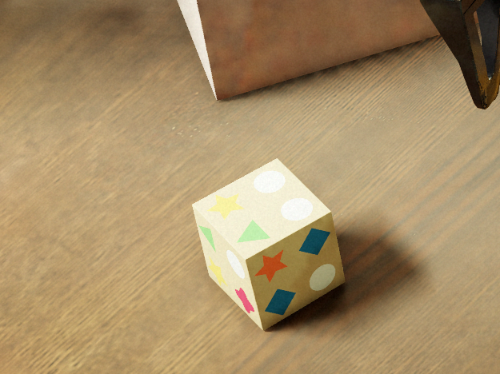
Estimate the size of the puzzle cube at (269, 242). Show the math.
Physical span ~ 6.9 cm
Edges: (233, 181), (306, 305)
Span in the image = sqrt((306 - 233)**2 + (305 - 181)**2) = 144 px
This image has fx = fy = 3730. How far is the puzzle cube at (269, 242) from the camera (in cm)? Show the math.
Depth = focal length * physical span / span in the image = 3730 * 6.9 / 144 = 178.7 cm
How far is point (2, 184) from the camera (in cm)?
188.7
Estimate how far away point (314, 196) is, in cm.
177.7
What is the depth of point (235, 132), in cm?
189.3
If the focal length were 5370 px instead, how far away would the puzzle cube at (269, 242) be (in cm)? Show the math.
Depth = focal length * physical span / span in the image = 5370 * 6.9 / 144 = 257.3 cm
